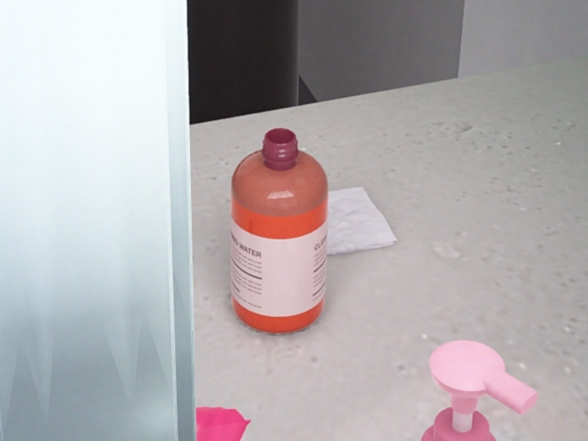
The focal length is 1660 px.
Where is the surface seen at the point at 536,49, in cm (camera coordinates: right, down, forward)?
(31.0, -21.8, 212.1)

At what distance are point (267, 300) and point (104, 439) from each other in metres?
0.69

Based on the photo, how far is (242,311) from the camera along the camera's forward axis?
1.21 meters

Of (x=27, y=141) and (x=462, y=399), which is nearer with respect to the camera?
(x=27, y=141)

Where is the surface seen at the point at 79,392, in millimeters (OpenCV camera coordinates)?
(-63, 50, 489)

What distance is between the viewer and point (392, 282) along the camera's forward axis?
1.27m

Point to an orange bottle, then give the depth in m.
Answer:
[281,287], 1.186 m

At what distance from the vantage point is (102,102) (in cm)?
43.4

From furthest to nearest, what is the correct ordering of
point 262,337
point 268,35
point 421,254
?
point 268,35 → point 421,254 → point 262,337

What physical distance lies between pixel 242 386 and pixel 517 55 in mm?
1110

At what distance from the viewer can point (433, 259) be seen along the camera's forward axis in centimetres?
129.3

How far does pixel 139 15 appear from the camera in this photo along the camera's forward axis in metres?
0.42

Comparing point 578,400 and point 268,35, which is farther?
point 268,35

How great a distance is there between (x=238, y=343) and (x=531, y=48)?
1036mm

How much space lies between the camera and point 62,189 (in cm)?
44.6

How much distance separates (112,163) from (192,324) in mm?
95

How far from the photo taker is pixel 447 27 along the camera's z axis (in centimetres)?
237.1

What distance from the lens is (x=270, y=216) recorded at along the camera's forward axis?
1149 mm
